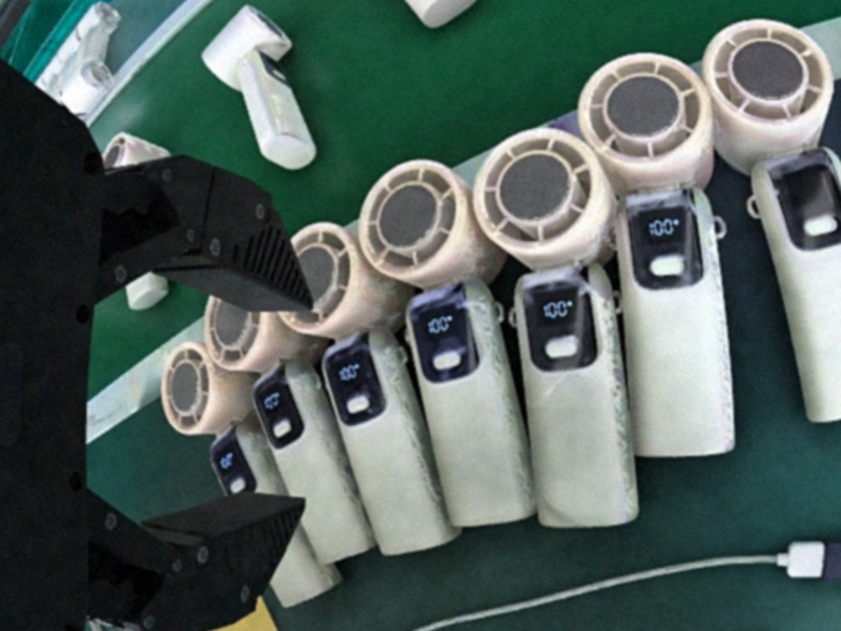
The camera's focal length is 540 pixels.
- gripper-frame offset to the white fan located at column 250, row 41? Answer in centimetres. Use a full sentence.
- In the gripper's own frame, the offset from the fingertips to the white fan located at column 250, row 41 is 10.8 cm left, 27.2 cm up and 10.9 cm forward.
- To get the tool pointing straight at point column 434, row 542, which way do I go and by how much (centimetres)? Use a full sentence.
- Aiming the tool tip at point column 434, row 542 without moving forward requires 5.1 cm right and 6.4 cm down.
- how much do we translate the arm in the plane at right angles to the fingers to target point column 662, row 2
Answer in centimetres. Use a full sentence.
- Centering the claw on point column 662, row 2 means moving it 17.8 cm right and 23.3 cm up.
